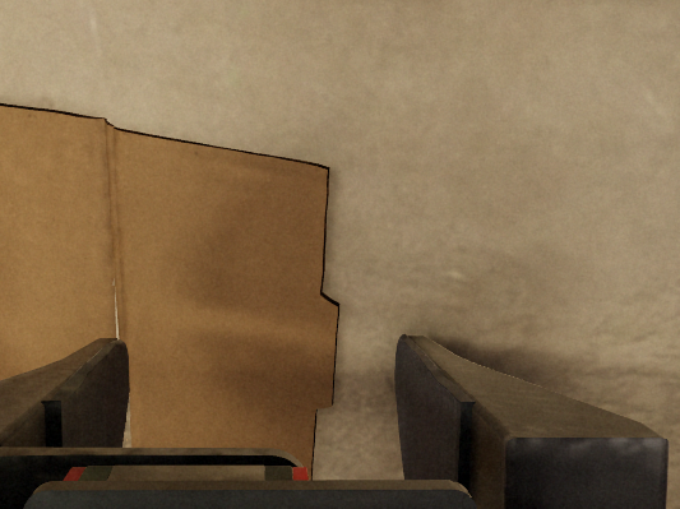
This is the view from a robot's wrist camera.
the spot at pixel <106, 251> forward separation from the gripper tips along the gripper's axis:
0.022 metres
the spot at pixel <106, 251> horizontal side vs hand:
left
